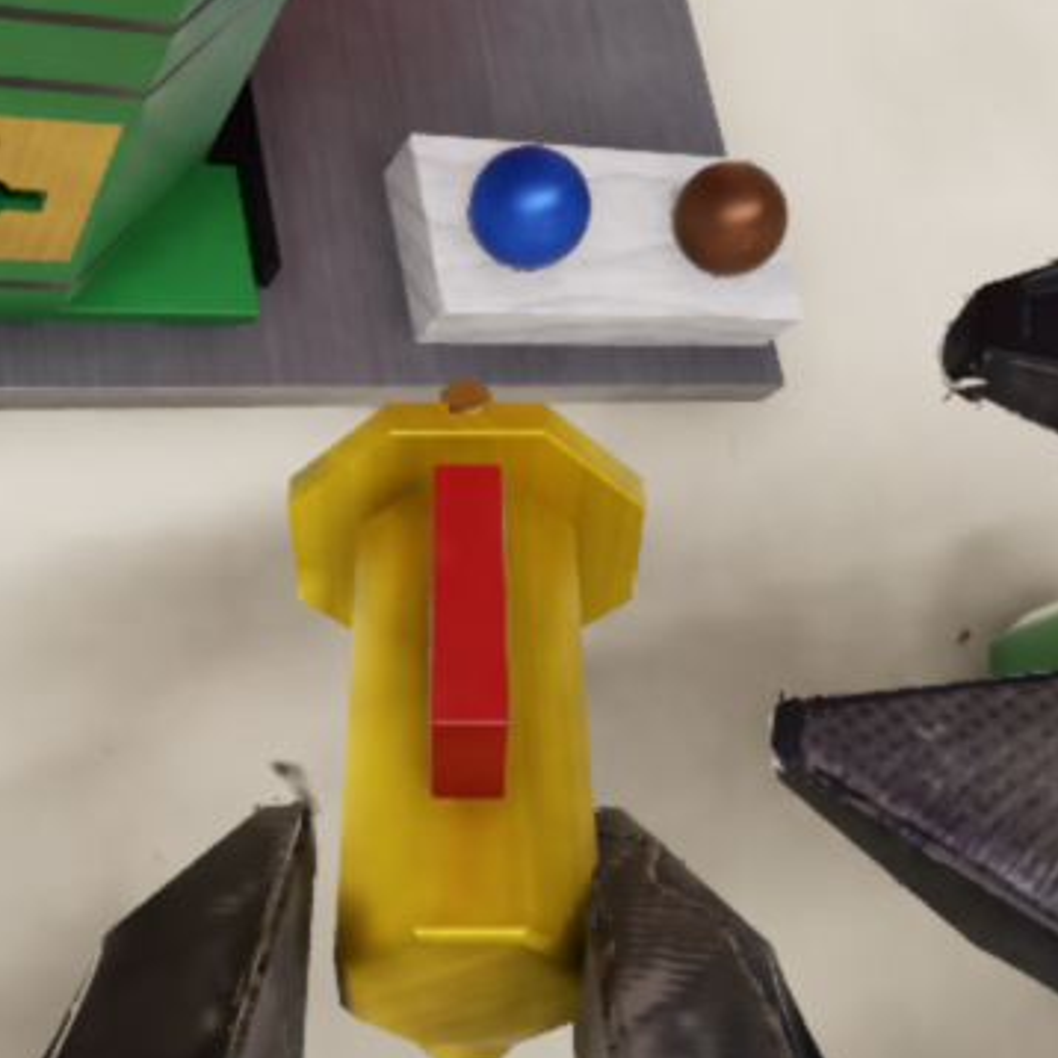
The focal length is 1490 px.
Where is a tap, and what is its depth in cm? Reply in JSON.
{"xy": [492, 719], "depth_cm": 7.4}
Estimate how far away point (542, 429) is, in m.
0.090
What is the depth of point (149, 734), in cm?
16.3
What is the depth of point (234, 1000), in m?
0.066
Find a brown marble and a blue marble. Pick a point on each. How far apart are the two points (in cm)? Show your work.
Brown marble: at (731, 229), depth ≈ 18.8 cm
Blue marble: at (521, 196), depth ≈ 17.4 cm
Gap across the image ≈ 2.7 cm
Depth gap = 18.8 - 17.4 = 1.4 cm
Total distance = √(gap across the image² + depth gap²) = √(2.7² + 1.4²) = 3.0 cm
